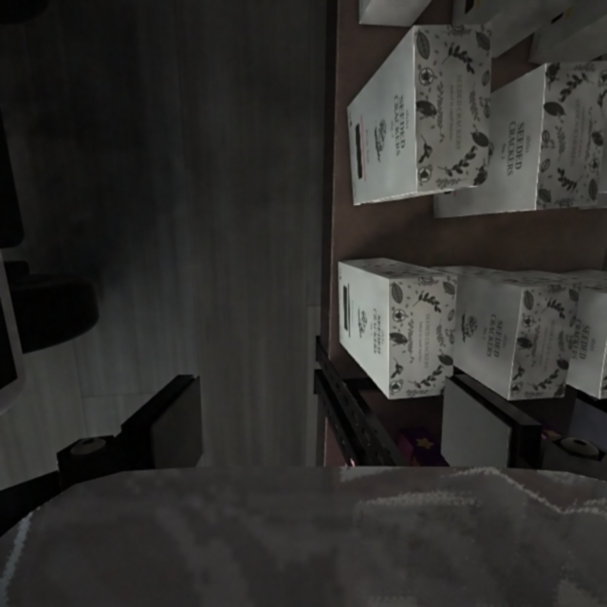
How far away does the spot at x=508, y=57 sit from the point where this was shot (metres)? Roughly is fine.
0.44m
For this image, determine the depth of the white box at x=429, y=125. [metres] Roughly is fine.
0.27m
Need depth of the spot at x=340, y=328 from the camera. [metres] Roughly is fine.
0.48m
